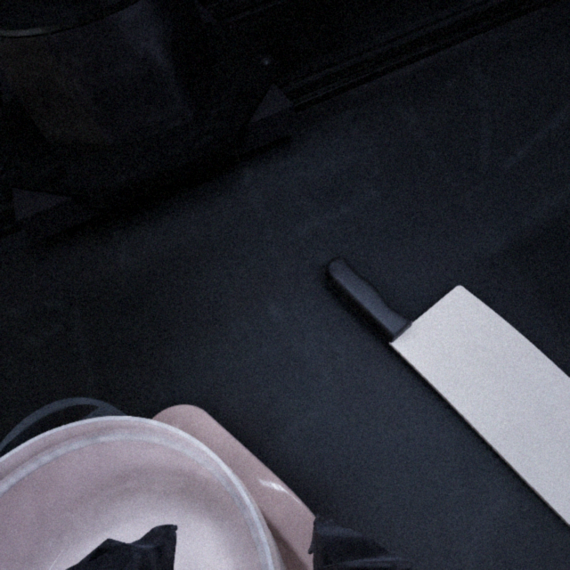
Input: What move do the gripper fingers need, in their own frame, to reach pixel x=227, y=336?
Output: 21 mm to the left / 16 mm up / 133 mm forward
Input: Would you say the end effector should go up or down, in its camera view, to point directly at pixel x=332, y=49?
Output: Up
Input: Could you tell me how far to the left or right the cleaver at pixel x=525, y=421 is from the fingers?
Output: 108 mm to the right
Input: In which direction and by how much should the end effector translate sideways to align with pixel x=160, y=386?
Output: 52 mm to the left
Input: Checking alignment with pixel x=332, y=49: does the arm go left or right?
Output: Right
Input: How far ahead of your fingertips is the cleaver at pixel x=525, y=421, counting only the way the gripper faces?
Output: 79 mm
